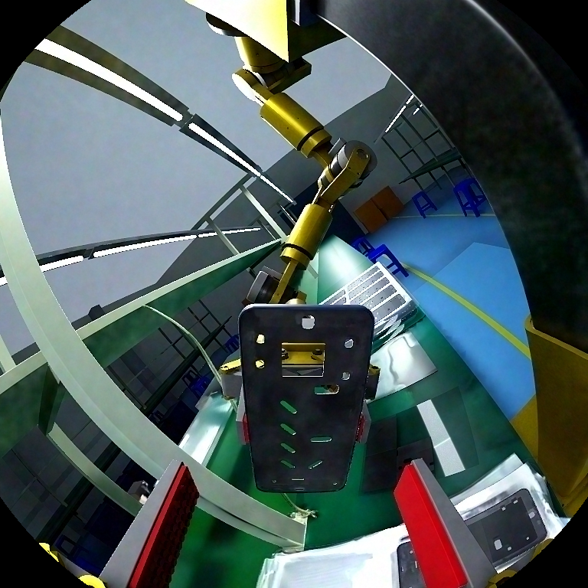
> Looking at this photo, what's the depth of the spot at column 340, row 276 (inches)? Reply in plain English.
Its depth is about 62.7 in.
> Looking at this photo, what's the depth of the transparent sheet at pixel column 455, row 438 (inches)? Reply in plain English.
Its depth is about 10.1 in.
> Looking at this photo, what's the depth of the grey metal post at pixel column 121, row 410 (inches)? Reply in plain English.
Its depth is about 8.2 in.
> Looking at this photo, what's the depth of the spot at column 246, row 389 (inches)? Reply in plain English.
Its depth is about 5.4 in.
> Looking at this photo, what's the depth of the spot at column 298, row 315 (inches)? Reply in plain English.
Its depth is about 5.1 in.
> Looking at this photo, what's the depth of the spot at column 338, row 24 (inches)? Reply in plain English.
Its depth is about 4.9 in.
